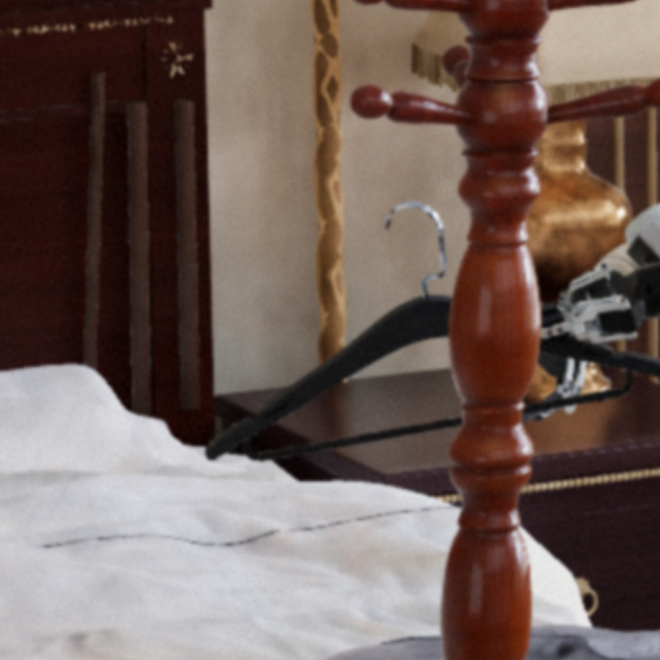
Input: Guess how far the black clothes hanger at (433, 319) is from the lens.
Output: Approximately 4.43 m
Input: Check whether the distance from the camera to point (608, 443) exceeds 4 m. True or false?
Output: True
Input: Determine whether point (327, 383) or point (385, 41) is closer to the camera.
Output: Point (327, 383)
